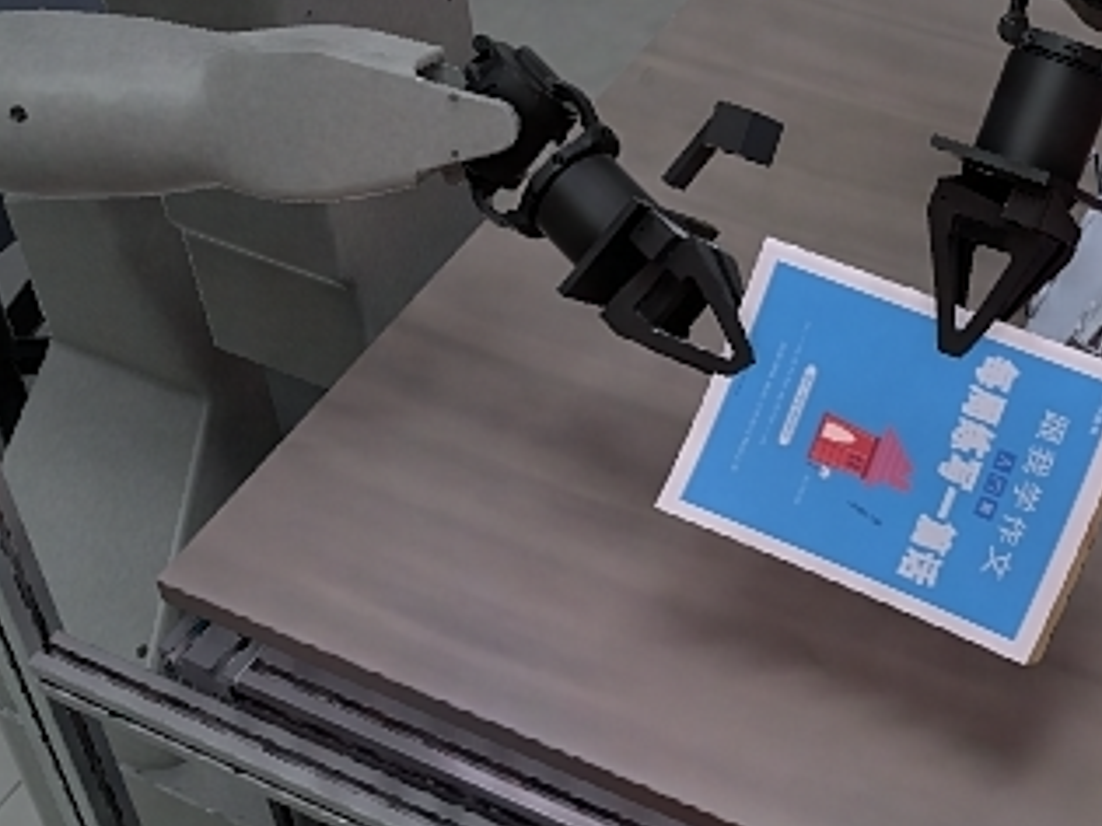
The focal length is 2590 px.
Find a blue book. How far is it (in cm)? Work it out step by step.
Location: (837, 446)
Edge pixels: (734, 374), (1098, 524)
Apparent size = √((1098 - 734)² + (524 - 374)²) = 394 px
Physical size ≈ 21.5 cm
Distance = focal length × physical size / apparent size = 2590 × 21.5 / 394 = 141.3 cm
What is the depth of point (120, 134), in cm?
145.0
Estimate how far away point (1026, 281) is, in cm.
130.8
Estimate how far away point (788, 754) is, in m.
1.395
